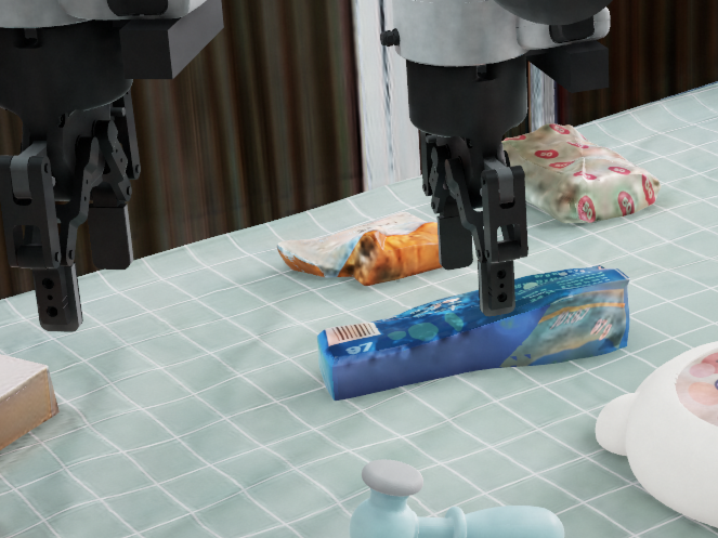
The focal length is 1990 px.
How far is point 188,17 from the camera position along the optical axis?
3.294ft

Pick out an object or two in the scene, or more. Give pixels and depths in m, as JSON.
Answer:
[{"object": "blue toy hammer", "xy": [496, 528], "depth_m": 1.112}, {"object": "blue snack package", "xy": [407, 343], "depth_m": 1.339}]

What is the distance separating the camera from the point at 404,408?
1318 millimetres

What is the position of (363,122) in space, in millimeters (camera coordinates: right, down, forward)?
(4, -134, 1830)

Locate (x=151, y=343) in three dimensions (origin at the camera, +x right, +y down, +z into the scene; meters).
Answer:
(-0.150, 0.054, 1.432)

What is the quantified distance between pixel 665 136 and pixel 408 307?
416 millimetres

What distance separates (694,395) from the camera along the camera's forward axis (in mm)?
1210

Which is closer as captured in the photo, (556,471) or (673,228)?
(556,471)

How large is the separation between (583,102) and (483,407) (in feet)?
3.414

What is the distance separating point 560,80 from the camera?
1239 mm

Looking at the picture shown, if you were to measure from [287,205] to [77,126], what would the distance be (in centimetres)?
79.1

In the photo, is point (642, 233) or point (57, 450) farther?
point (642, 233)

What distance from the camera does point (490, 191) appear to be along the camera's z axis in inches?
47.49

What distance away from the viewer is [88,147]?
1.037m

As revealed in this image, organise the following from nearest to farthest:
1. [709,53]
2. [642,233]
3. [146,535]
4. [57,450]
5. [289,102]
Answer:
[146,535], [57,450], [642,233], [289,102], [709,53]

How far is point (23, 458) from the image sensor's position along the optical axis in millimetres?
1280

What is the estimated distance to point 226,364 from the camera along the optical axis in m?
1.392

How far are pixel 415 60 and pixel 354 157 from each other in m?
0.627
